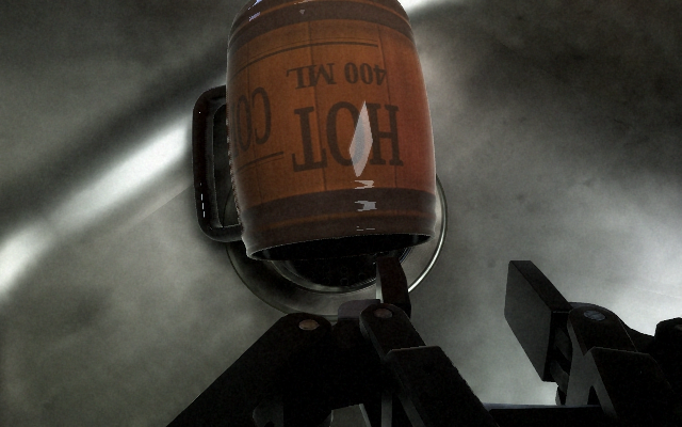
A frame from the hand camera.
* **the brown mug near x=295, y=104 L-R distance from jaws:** left by 55 mm
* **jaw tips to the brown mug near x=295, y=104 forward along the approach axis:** 37 mm
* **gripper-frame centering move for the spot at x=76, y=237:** left by 175 mm / down by 13 mm
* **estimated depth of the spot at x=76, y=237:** 256 mm
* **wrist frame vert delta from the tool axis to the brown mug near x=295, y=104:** up by 57 mm
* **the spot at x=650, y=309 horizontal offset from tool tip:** right by 105 mm
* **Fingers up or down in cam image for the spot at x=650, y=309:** down
